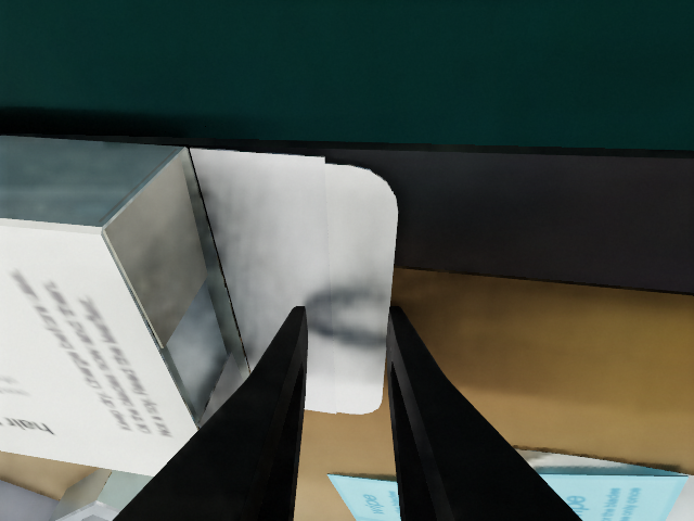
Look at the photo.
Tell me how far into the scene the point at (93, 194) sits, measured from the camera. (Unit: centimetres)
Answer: Approximately 7.5 centimetres.
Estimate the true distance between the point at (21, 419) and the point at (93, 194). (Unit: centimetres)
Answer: approx 9.2 centimetres
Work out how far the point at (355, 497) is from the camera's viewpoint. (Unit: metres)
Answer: The point at (355, 497) sits about 0.205 metres away.
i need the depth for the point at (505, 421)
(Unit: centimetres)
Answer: Close to 14.4 centimetres.
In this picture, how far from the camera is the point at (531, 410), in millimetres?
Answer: Roughly 137 millimetres.
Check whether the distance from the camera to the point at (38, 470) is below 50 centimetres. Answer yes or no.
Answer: yes
